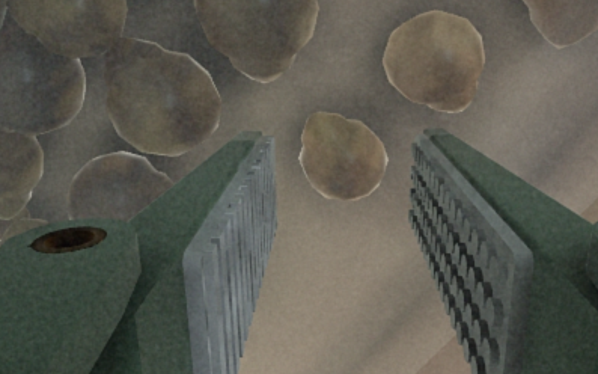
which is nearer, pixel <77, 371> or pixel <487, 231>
Pixel <77, 371>
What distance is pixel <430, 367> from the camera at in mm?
~156 millimetres
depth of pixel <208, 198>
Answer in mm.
~72 millimetres
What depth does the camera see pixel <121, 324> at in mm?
~42 millimetres
